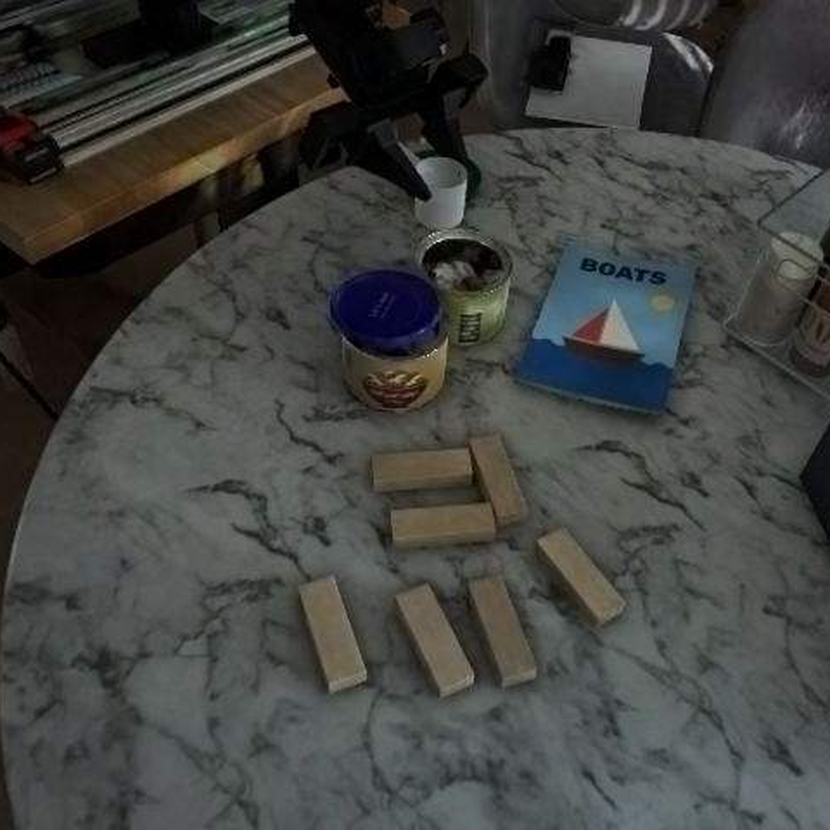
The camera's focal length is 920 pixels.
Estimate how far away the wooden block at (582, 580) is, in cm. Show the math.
True span ≈ 7.6 cm
Edge pixels: (546, 535), (611, 617)
Apparent span = √((611 - 546)² + (617 - 535)²) = 105 px
Depth = focal length × true span / apparent span = 920 × 7.6 / 105 = 66.6 cm
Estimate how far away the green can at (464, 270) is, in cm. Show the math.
True span ≈ 10.3 cm
Edge pixels: (444, 229), (496, 335)
Apparent span = √((496 - 444)² + (335 - 229)²) = 118 px
Depth = focal length × true span / apparent span = 920 × 10.3 / 118 = 80.3 cm
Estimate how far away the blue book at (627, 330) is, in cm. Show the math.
True span ≈ 12.8 cm
Edge pixels: (541, 311), (679, 343)
Apparent span = √((679 - 541)² + (343 - 311)²) = 142 px
Depth = focal length × true span / apparent span = 920 × 12.8 / 142 = 82.9 cm
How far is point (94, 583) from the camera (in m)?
0.617
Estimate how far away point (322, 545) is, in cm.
66.0
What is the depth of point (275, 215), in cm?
88.0
